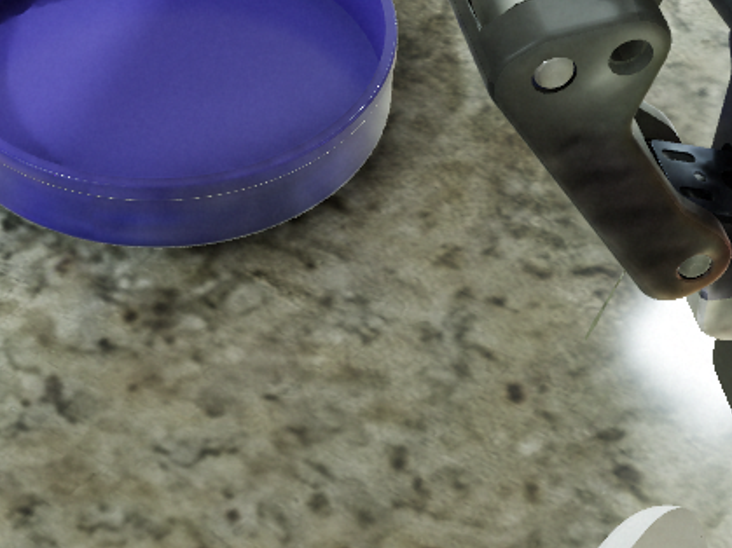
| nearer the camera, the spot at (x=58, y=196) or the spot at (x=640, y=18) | spot at (x=640, y=18) |
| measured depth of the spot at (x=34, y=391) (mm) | 496 |
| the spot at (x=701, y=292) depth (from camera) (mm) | 327 |
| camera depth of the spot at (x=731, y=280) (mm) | 325 |
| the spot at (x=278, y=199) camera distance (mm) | 525 |
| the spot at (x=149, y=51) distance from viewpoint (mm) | 573 |
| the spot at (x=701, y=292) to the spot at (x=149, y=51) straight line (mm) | 274 |
